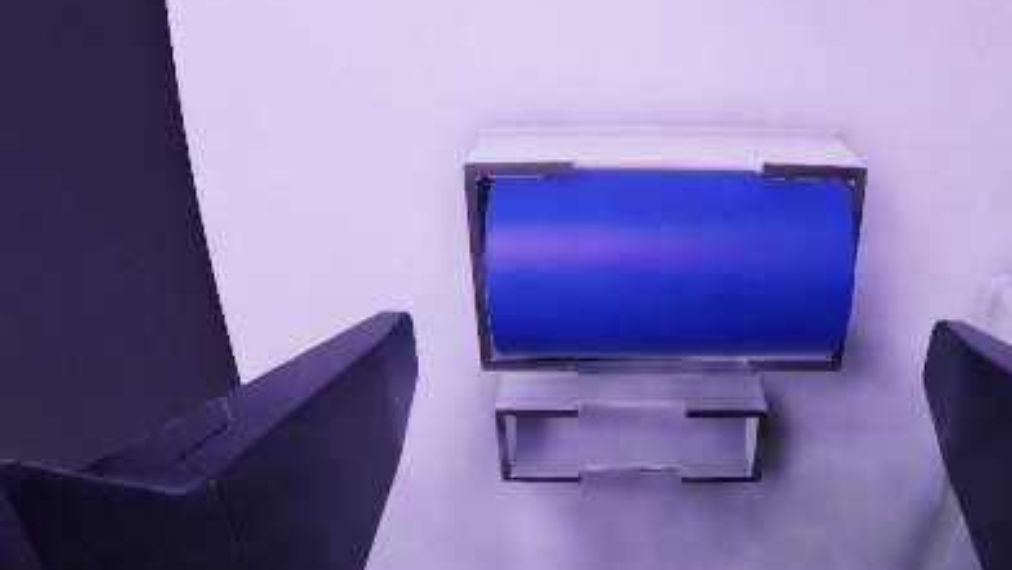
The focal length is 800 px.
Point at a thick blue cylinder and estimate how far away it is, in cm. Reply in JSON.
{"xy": [780, 264], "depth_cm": 12.1}
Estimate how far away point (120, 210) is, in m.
0.15
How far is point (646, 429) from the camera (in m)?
0.17
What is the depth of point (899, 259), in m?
0.15
